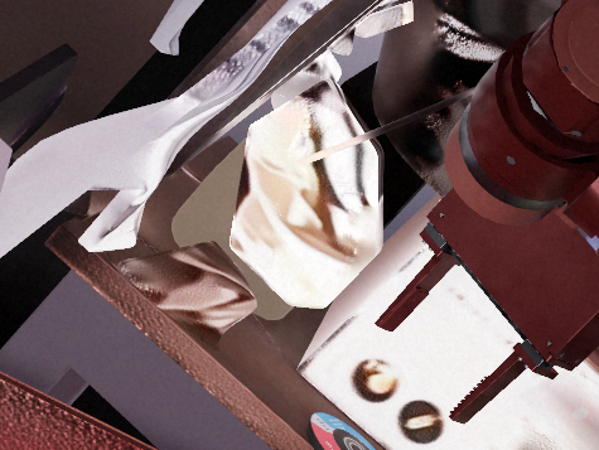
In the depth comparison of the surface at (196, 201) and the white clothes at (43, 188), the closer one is the white clothes at (43, 188).
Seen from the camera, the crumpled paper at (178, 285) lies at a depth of seven feet.
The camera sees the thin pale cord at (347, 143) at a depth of seven feet.
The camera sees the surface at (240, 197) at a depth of seven feet.
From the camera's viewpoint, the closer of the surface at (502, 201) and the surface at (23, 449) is the surface at (502, 201).
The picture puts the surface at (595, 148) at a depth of five feet.
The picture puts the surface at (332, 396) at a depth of seven feet.
